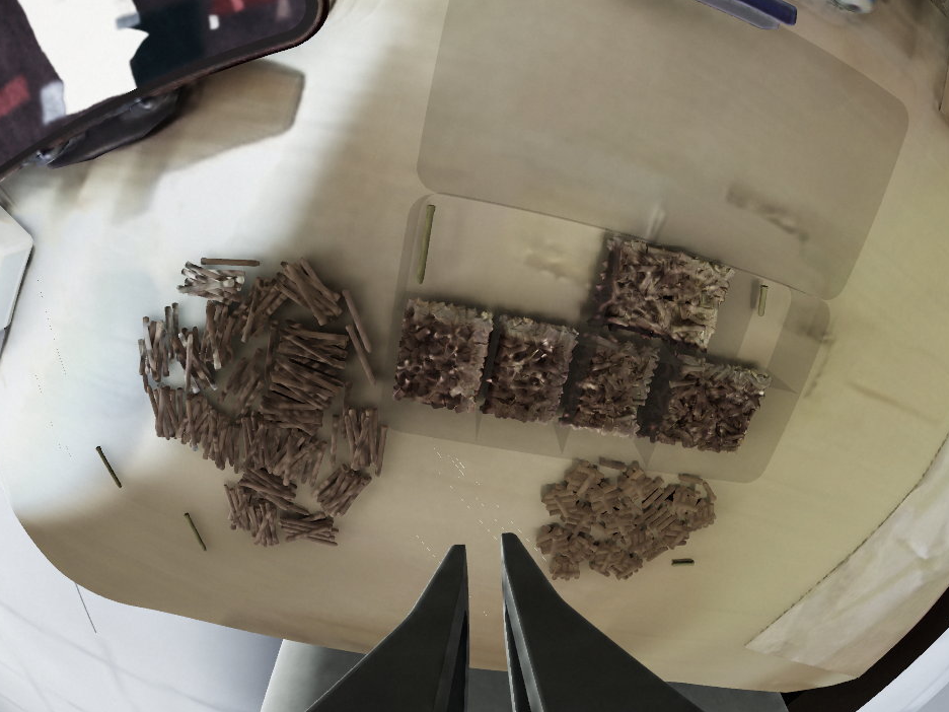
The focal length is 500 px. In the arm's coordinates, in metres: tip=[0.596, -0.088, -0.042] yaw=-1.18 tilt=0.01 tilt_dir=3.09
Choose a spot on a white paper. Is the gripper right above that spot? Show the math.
White paper: at (928, 557)
Going straight down, the gripper lands at: (481, 441)
Error right in the image: about 0.263 m
Error up in the image: about -0.101 m
Image right, in the arm's axes = (cos(yaw), sin(yaw)) = (cos(-1.18), sin(-1.18)) = (0.381, -0.925)
Image up, in the arm's axes = (-sin(yaw), cos(yaw)) = (0.925, 0.381)
Move = error right * image right + error up * image up = 0.263 * (0.381, -0.925) + (-0.101) * (0.925, 0.381) = (0.007, -0.282) m
Goal = tip + move = (0.596, -0.088) + (0.007, -0.282) = (0.603, -0.370) m
Length of the move = sqrt(0.007^2 + (-0.282)^2) = 0.282 m
Lined up (within 0.02 m)? 0.282 >= 0.02, so no
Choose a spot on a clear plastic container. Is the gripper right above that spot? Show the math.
Clear plastic container: at (624, 144)
Going straight down, the gripper lands at: (481, 441)
Error right in the image: about 0.035 m
Error up in the image: about 0.090 m
Image right, in the arm's axes = (cos(yaw), sin(yaw)) = (cos(-1.18), sin(-1.18)) = (0.381, -0.925)
Image up, in the arm's axes = (-sin(yaw), cos(yaw)) = (0.925, 0.381)
Move = error right * image right + error up * image up = 0.035 * (0.381, -0.925) + 0.090 * (0.925, 0.381) = (0.097, 0.002) m
Goal = tip + move = (0.596, -0.088) + (0.097, 0.002) = (0.693, -0.086) m
Length of the move = sqrt(0.097^2 + 0.002^2) = 0.097 m
Lined up (within 0.02 m)? 0.097 >= 0.02, so no
